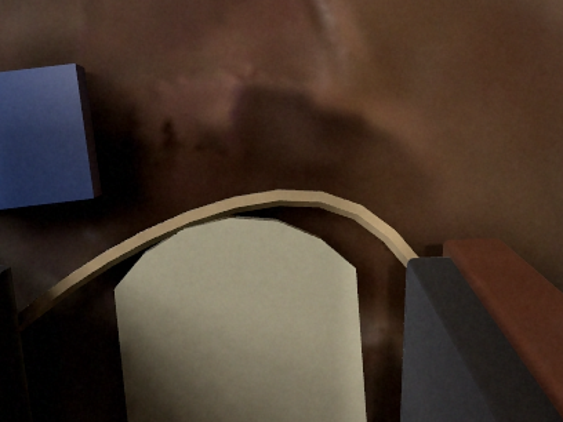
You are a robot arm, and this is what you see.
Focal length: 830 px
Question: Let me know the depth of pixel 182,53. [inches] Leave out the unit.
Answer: 2.6

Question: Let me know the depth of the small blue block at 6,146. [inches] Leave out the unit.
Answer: 2.4

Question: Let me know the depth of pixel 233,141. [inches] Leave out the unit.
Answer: 2.6

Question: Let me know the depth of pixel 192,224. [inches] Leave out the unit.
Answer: 2.5

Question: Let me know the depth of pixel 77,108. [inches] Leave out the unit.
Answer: 2.4

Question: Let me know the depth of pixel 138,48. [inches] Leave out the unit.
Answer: 2.6

